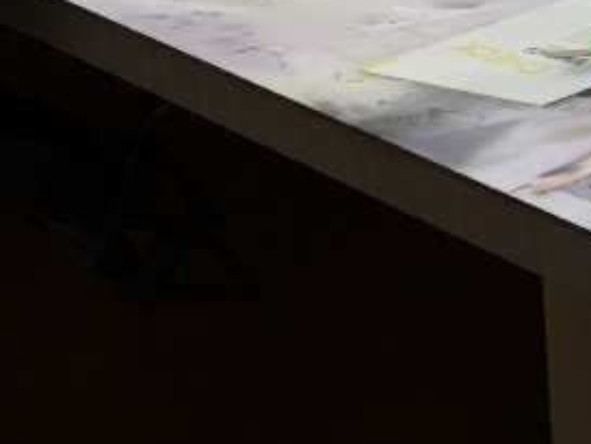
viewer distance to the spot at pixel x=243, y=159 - 2.30 m
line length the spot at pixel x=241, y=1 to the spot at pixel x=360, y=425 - 0.88 m
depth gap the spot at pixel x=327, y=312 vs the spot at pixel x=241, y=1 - 0.80 m
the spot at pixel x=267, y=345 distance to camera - 2.35 m
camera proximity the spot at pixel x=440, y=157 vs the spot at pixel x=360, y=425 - the spot at pixel x=440, y=157
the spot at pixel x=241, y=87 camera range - 1.44 m
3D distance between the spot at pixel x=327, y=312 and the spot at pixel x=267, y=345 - 0.05 m
